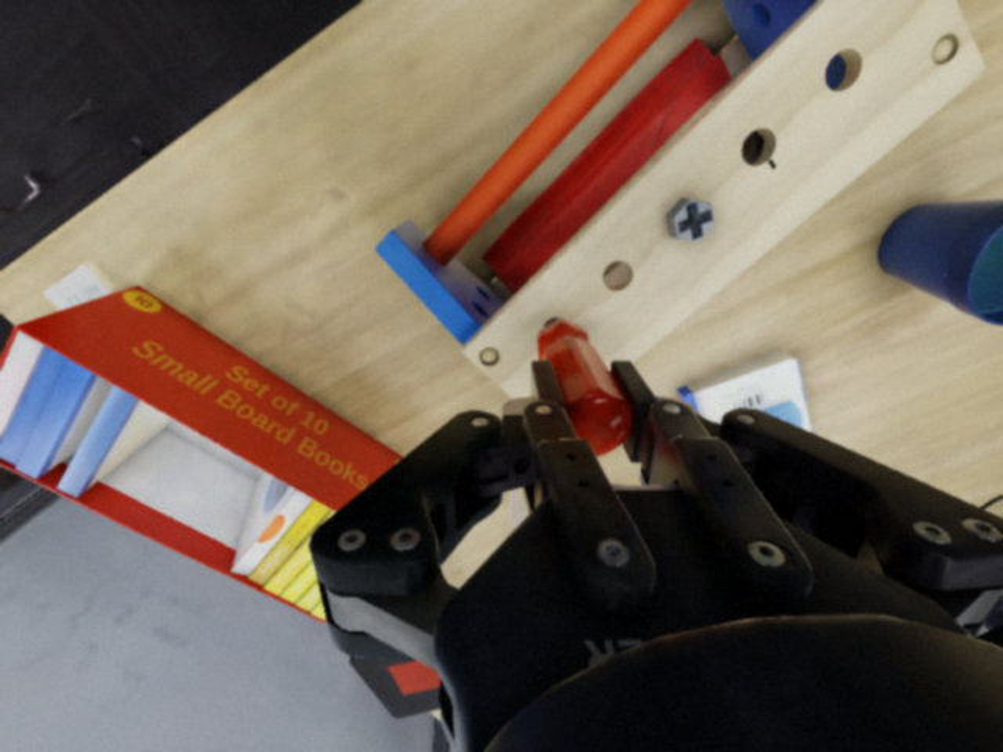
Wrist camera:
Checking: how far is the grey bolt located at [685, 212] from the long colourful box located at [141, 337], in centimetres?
34 centimetres.
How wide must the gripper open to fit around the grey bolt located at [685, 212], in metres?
0.02 metres.
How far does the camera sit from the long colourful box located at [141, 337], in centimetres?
30 centimetres.
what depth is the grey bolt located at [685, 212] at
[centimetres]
20 centimetres.
